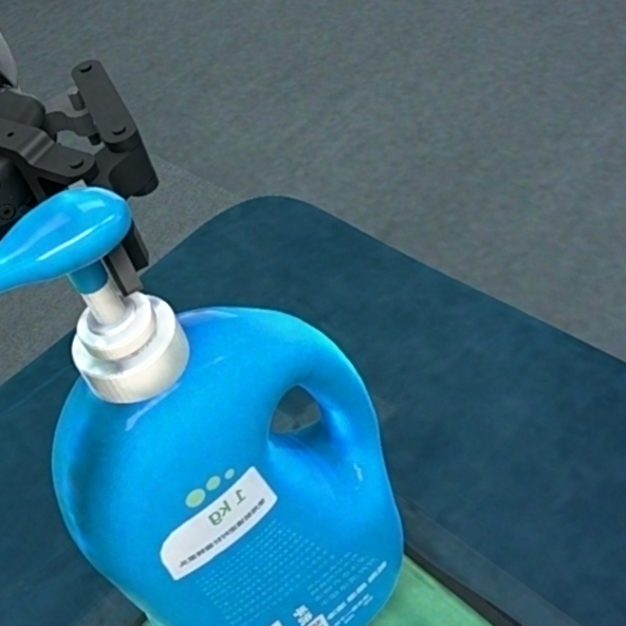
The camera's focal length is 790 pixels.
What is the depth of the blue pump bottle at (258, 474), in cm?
31.9
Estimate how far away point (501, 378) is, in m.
0.565
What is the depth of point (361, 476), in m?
0.358
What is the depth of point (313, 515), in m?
0.325
